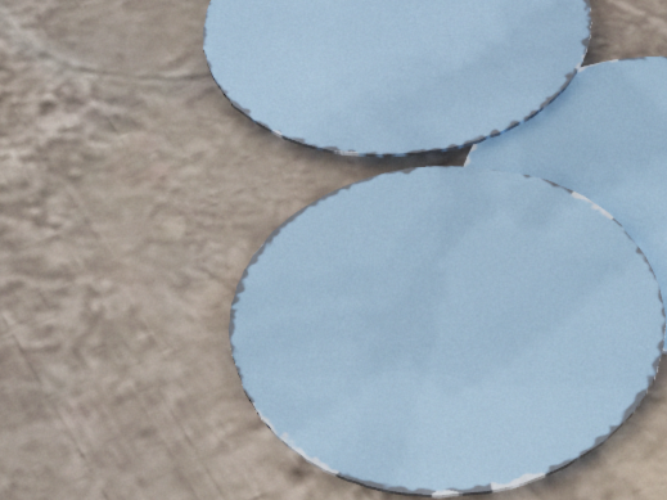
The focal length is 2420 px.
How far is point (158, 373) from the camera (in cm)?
65.0
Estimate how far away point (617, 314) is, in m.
0.654
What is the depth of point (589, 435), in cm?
62.9
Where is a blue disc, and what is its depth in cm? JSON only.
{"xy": [431, 346], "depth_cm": 65.0}
